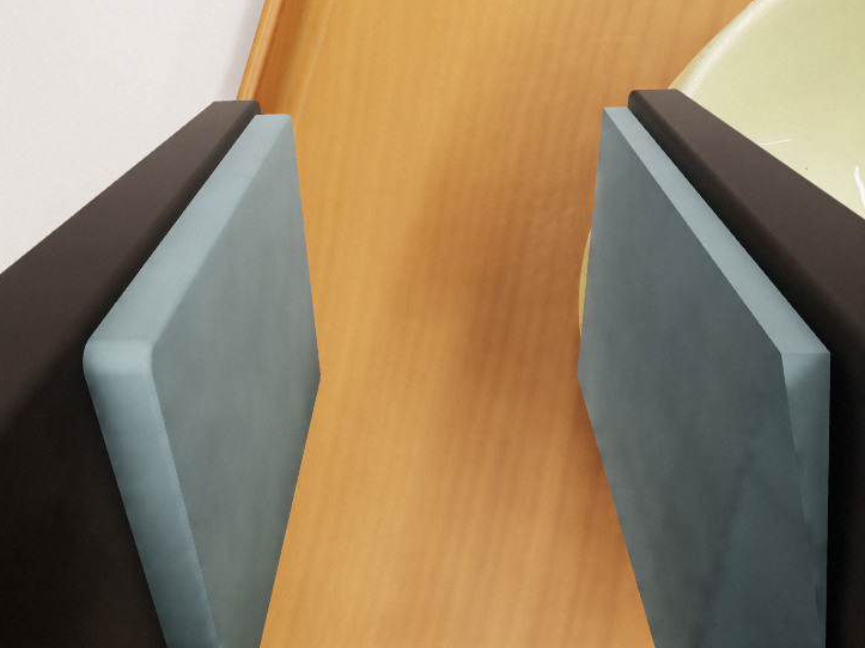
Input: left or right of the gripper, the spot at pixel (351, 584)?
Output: left
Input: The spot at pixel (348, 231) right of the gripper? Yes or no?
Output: no
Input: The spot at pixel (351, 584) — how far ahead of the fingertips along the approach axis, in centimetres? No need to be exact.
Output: approx. 5 centimetres
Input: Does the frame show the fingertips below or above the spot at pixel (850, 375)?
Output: above
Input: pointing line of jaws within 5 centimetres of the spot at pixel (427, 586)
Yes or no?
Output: no
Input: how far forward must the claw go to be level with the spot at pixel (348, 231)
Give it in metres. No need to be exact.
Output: approx. 0.09 metres
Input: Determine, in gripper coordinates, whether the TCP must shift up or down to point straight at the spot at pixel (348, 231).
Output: down
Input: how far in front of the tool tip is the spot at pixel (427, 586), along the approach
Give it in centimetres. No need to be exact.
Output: approx. 5 centimetres
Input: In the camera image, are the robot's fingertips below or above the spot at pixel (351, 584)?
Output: above
